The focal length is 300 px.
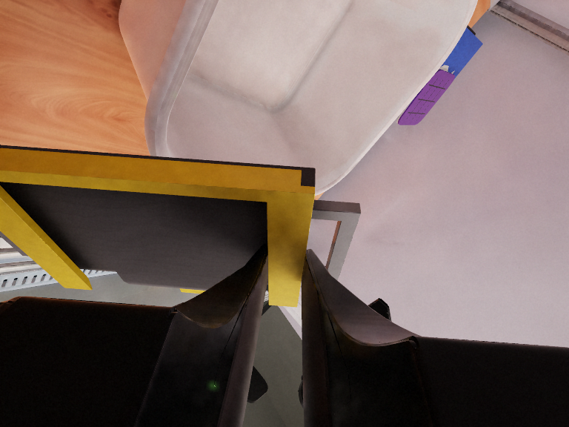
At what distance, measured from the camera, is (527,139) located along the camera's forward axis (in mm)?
700

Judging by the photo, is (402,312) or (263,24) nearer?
(263,24)

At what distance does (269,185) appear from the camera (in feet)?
0.33

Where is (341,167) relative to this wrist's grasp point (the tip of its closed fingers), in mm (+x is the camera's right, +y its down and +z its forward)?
(86, -86, 319)

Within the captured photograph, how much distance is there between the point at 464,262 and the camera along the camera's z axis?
765 millimetres

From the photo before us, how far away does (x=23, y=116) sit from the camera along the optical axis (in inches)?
11.13

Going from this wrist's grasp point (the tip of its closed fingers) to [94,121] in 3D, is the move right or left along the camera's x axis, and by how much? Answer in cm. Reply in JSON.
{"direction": "left", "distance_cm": 20.9}

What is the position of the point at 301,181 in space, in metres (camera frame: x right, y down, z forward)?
(0.006, -0.011, 0.101)

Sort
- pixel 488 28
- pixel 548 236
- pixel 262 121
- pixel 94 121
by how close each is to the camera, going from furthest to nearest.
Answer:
pixel 488 28 > pixel 548 236 > pixel 262 121 > pixel 94 121

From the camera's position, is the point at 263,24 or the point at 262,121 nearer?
the point at 263,24

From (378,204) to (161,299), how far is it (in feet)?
2.12

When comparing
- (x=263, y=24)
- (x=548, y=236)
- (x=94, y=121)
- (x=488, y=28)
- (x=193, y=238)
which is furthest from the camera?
(x=488, y=28)

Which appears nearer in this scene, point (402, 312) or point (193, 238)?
point (193, 238)

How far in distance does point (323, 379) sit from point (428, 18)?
42.9 centimetres

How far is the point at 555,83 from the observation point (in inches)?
26.52

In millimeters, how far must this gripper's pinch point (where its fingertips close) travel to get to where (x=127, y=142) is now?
320

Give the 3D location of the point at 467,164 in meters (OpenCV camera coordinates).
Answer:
(0.468, -0.126, 0.763)

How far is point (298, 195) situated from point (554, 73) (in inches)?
35.06

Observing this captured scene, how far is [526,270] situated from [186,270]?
82.4cm

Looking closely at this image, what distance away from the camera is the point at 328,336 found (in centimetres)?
7.5

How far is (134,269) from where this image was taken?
0.555ft

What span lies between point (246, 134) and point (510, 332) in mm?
779

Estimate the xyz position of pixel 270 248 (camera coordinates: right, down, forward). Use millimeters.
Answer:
(-6, 15, 124)

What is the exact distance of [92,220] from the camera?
0.14 meters

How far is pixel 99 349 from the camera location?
28mm

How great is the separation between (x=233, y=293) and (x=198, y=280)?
0.10m

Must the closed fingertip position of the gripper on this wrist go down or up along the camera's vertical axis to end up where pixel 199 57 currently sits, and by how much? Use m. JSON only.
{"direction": "up", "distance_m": 0.195}
